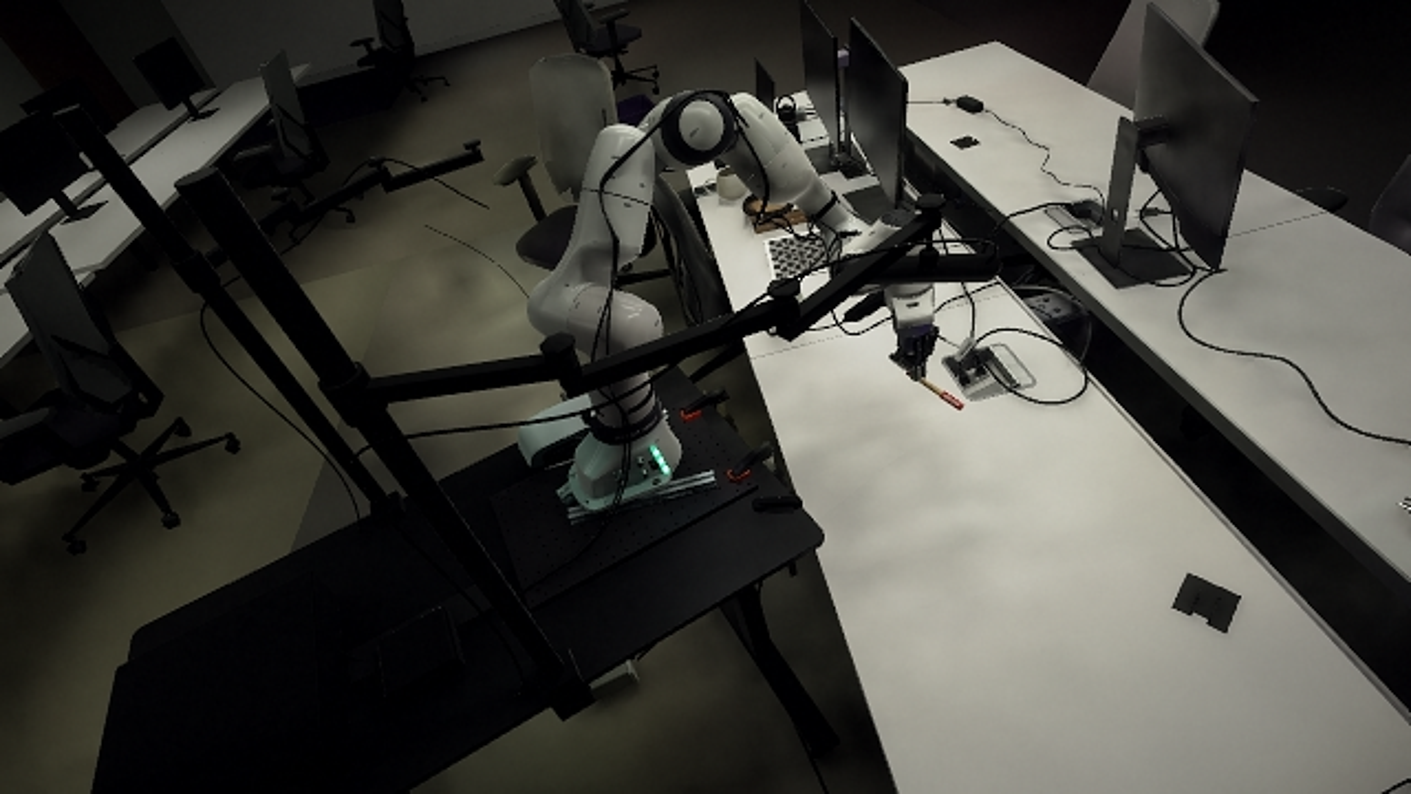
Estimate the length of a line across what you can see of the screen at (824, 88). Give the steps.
Real span ≈ 52.1 cm
Edges: (813, 9), (836, 171)
Span in pixels = √((836 − 813)² + (171 − 9)²) = 164 px
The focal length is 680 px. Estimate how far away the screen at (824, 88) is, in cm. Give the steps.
Depth = focal length × real span / span in pixels = 680 × 52.1 / 164 = 216.0 cm
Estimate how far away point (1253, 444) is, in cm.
125.9
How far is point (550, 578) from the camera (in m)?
1.195
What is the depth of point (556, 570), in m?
1.194
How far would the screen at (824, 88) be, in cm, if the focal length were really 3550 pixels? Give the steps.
Depth = focal length × real span / span in pixels = 3550 × 52.1 / 164 = 1127.8 cm
